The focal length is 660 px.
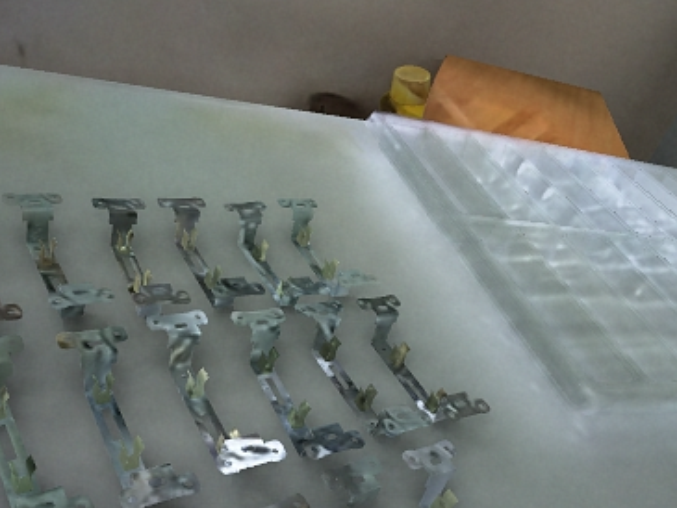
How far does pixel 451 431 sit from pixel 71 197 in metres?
0.29

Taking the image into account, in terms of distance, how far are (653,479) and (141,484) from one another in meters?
0.30

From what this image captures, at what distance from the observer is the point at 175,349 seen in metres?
0.34

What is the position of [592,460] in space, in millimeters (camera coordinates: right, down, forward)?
(152, 123, 378)

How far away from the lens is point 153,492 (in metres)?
0.25

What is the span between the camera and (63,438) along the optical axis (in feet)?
0.96

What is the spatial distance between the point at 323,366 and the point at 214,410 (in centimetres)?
7.5

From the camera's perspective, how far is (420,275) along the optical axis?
49.8 cm

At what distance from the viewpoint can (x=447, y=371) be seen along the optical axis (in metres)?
0.41

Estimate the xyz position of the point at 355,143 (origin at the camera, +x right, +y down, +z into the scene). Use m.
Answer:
(0.018, -0.109, 0.674)

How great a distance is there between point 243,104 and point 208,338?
13.92 inches

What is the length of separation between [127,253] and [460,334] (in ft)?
0.73

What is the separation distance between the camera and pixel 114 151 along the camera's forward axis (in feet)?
1.69

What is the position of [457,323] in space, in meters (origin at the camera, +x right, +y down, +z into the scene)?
(0.084, 0.049, 0.458)

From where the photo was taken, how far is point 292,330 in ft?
1.31

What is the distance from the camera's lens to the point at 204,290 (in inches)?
15.92

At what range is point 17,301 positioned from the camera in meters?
0.35
